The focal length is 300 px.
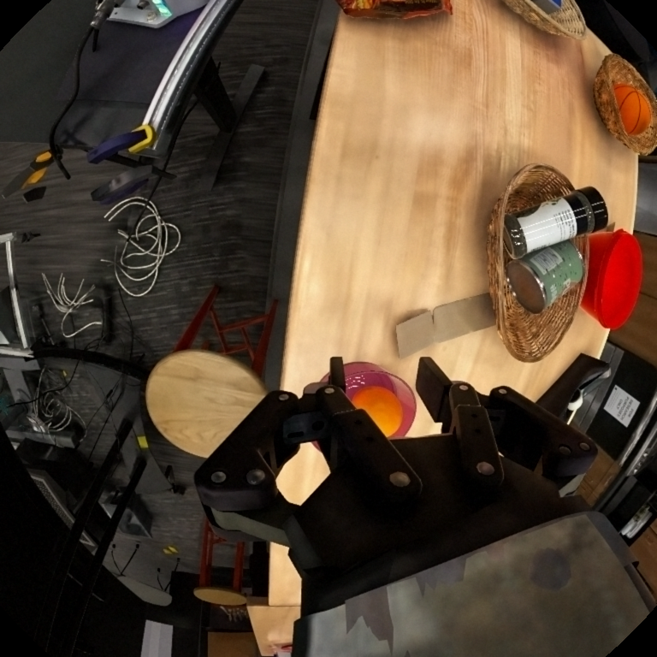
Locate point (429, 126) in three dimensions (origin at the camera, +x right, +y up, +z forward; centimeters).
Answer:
(10.4, 20.8, 24.2)

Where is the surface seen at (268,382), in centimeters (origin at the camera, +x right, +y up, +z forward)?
(-30.5, -27.4, 145.9)

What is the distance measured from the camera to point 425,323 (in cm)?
31.3

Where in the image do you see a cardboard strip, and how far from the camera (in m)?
[458,317], 0.322 m

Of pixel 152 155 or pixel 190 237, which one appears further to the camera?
pixel 190 237

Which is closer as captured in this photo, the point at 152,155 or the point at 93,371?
the point at 152,155

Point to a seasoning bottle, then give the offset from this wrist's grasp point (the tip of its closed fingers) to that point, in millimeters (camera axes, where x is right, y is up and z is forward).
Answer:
(576, 208), offset (218, 145, 37)

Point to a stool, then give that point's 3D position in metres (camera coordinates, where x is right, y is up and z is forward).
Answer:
[208, 399], at (-0.290, -0.173, 0.662)

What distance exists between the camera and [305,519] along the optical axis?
62mm

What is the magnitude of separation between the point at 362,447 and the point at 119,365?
1371 millimetres

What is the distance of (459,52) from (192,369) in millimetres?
746

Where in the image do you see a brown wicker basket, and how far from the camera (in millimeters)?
[522, 185], 251 millimeters

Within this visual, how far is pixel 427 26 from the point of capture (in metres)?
0.194

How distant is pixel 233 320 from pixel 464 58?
50.39 inches

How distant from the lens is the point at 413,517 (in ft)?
0.200

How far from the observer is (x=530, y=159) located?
0.265 m

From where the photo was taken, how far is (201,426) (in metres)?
0.688

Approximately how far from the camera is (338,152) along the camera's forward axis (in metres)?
0.244

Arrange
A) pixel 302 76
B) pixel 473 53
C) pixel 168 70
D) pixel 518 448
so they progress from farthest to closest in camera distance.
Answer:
1. pixel 302 76
2. pixel 168 70
3. pixel 473 53
4. pixel 518 448

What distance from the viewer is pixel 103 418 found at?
1.405 metres

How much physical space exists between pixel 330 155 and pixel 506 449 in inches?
10.49
